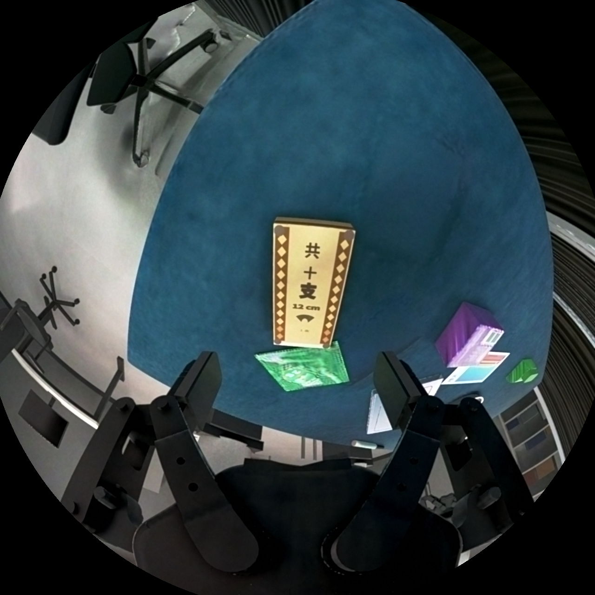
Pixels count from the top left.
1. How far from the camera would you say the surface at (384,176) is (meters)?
0.131 m
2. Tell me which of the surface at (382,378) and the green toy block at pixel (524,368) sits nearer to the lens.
the surface at (382,378)
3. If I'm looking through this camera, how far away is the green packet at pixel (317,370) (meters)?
0.254 m
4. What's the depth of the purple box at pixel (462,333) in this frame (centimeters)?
18.5 cm
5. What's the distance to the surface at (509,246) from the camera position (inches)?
5.8 in
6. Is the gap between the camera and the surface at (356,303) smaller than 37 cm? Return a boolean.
true
